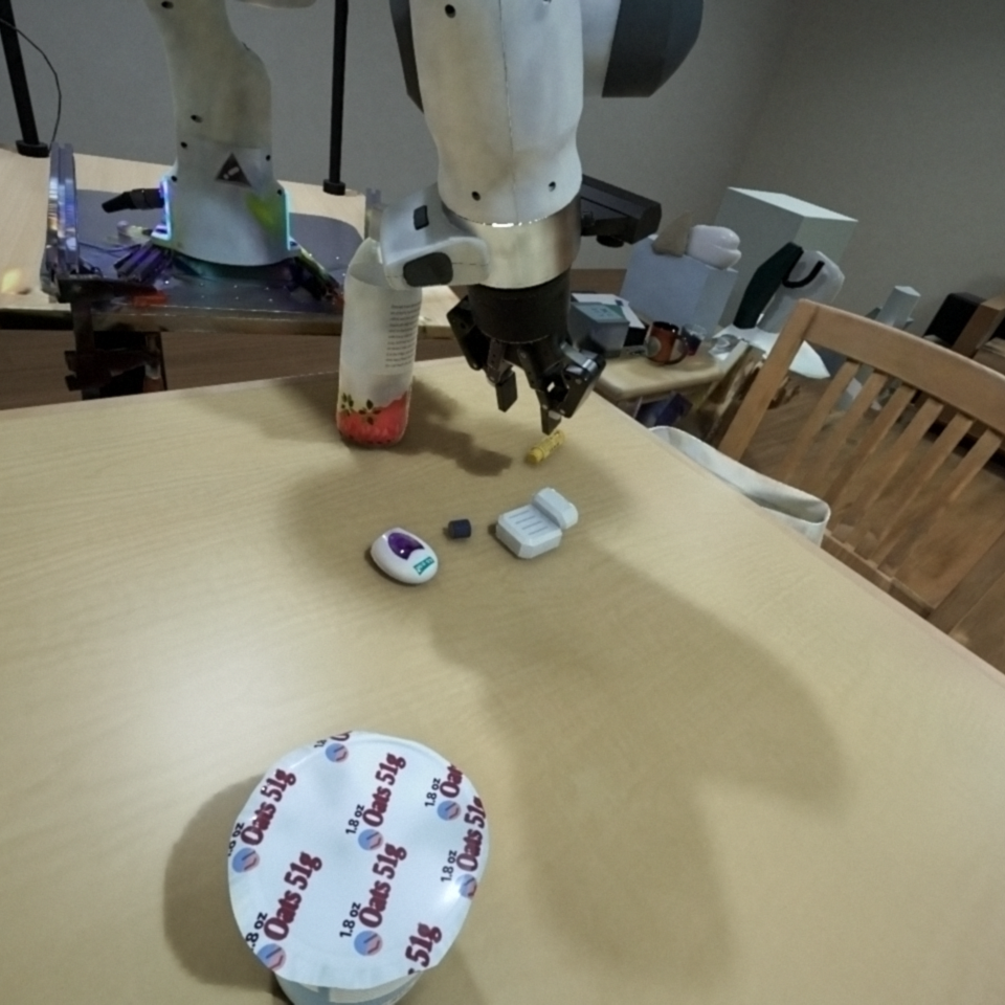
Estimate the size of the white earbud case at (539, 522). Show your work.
True size ≈ 6.4 cm
Edge pixels: (506, 544), (571, 503)
Size in pixels = √((571 - 506)² + (544 - 503)²) = 77 px
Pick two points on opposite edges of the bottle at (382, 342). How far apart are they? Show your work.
True size ≈ 6.4 cm
Edge pixels: (341, 340), (415, 345)
Size in pixels = √((415 - 341)² + (345 - 340)²) = 74 px
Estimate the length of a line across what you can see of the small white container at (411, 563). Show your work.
True size ≈ 4.8 cm
Edge pixels: (382, 535), (427, 579)
Size in pixels = √((427 - 382)² + (579 - 535)²) = 63 px
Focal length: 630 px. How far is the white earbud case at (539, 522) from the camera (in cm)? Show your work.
Depth = focal length × true size / size in pixels = 630 × 6.4 / 77 = 52.4 cm
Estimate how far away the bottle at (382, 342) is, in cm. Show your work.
Depth = focal length × true size / size in pixels = 630 × 6.4 / 74 = 54.5 cm
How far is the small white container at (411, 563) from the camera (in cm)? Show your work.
Depth = focal length × true size / size in pixels = 630 × 4.8 / 63 = 48.0 cm
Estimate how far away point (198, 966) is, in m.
0.266
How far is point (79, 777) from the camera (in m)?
0.314
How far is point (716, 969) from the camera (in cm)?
30.7
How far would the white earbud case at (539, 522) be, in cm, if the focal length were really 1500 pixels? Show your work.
Depth = focal length × true size / size in pixels = 1500 × 6.4 / 77 = 124.7 cm
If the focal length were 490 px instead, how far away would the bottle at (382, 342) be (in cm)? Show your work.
Depth = focal length × true size / size in pixels = 490 × 6.4 / 74 = 42.4 cm
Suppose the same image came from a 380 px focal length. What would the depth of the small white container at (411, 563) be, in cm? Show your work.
Depth = focal length × true size / size in pixels = 380 × 4.8 / 63 = 29.0 cm
